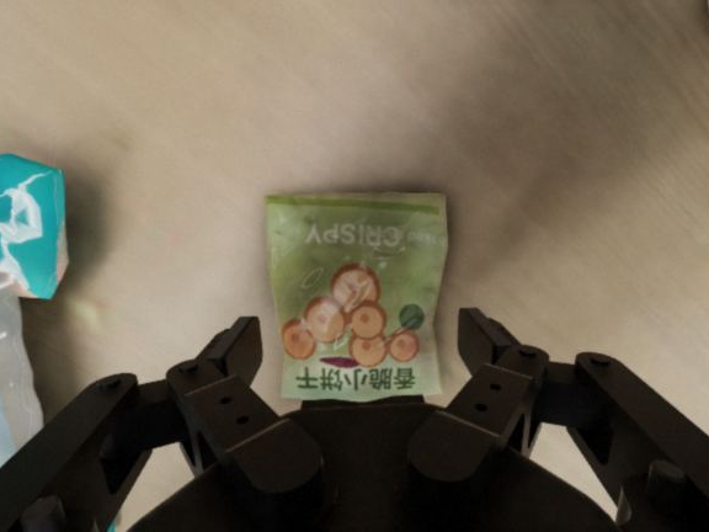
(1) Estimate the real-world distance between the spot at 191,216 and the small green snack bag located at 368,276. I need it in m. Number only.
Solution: 0.099
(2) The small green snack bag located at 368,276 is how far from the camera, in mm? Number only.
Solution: 161
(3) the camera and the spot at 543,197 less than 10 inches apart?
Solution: yes
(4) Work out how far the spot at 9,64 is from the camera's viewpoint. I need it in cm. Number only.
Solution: 16.7
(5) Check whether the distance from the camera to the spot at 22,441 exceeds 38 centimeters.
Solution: no
